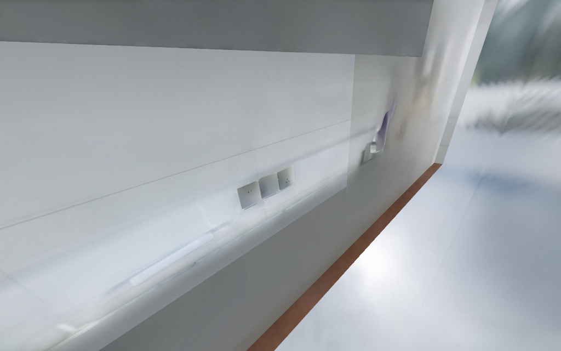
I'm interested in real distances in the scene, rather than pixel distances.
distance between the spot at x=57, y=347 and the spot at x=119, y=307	0.117 metres.
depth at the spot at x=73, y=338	0.410 metres.
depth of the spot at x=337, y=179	0.962 metres.
